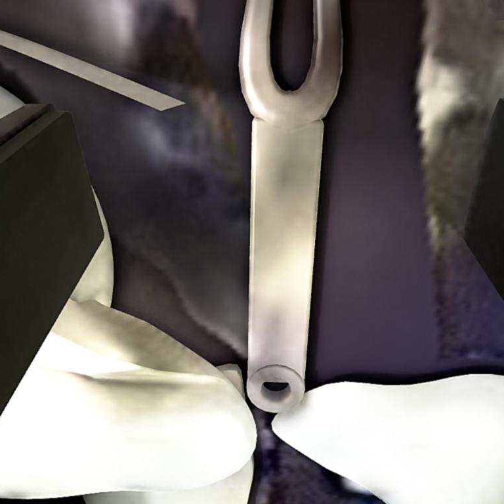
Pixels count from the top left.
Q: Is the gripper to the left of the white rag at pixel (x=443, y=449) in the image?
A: yes
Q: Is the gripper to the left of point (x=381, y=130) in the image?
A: yes
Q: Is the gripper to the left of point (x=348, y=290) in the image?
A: yes
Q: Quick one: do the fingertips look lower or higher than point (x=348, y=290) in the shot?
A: higher
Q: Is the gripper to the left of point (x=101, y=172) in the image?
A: no
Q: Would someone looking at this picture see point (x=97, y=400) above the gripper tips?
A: no
